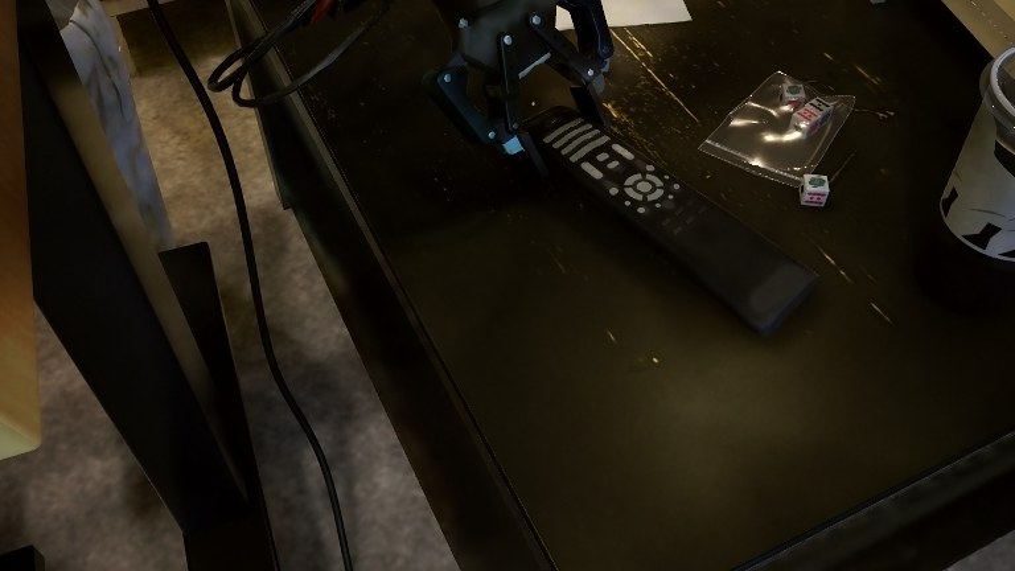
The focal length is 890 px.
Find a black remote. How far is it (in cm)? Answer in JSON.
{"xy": [763, 290], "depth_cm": 54.7}
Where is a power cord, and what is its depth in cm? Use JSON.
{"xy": [153, 7], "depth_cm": 63.5}
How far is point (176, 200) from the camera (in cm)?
118.8
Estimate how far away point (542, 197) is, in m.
0.634
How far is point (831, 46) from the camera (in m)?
0.750
